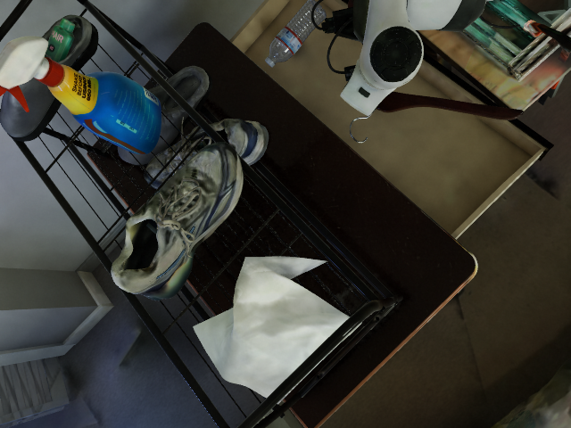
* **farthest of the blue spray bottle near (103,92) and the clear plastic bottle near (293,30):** the clear plastic bottle
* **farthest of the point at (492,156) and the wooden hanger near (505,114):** the point at (492,156)
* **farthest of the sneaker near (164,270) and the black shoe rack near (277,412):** the black shoe rack
